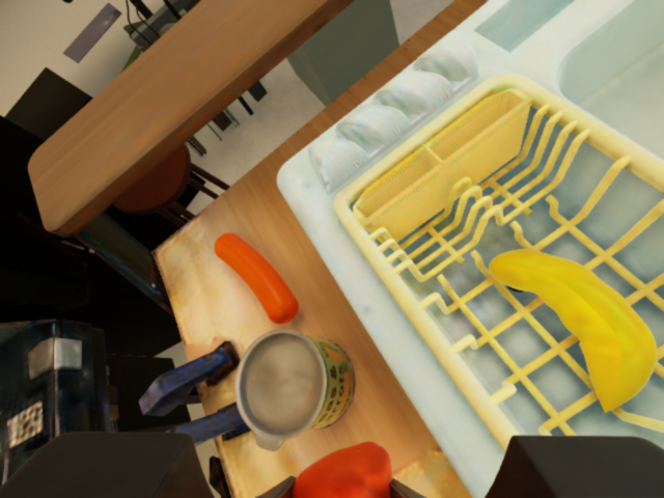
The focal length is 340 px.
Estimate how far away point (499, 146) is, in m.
0.197
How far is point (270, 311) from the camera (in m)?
0.267
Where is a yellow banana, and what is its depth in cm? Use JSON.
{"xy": [584, 313], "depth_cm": 16.2}
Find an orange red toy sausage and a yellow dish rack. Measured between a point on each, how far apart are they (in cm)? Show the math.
Orange red toy sausage: pixel (252, 272), depth ≈ 28.4 cm
Yellow dish rack: pixel (436, 149), depth ≈ 19.8 cm
Difference in the image plane ≈ 14.9 cm
Depth difference = 28.4 − 19.8 = 8.6 cm
Straight-line distance = √(difference in the image plane² + depth difference²) = √(14.9² + 8.6²) = 17.2 cm
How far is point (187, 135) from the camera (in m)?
0.286
